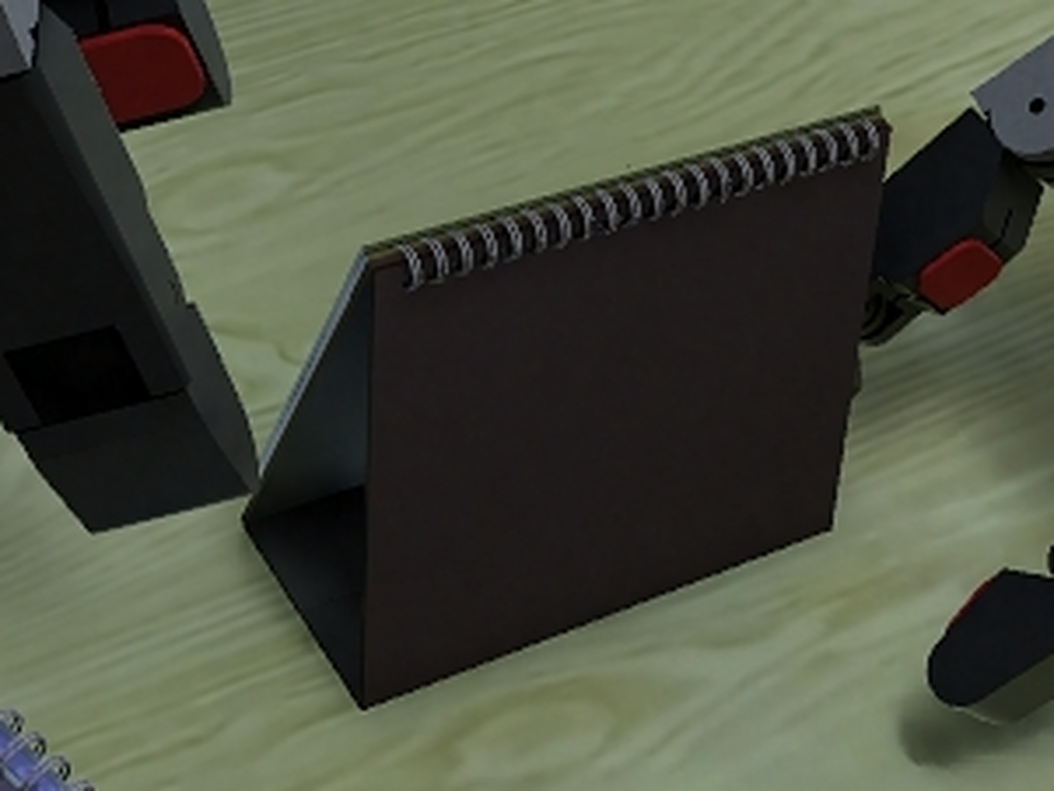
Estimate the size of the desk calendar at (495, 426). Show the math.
True span ≈ 22.4 cm
Edges: (241, 525), (868, 283)
Apparent span = √((868 − 241)² + (525 − 283)²) = 672 px
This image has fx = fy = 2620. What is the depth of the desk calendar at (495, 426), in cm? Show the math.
Depth = focal length × true span / apparent span = 2620 × 22.4 / 672 = 87.3 cm
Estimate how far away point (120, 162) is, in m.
0.538
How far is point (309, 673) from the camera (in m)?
0.841
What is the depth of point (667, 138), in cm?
106.9
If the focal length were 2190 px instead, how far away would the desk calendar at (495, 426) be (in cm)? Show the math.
Depth = focal length × true span / apparent span = 2190 × 22.4 / 672 = 73.0 cm
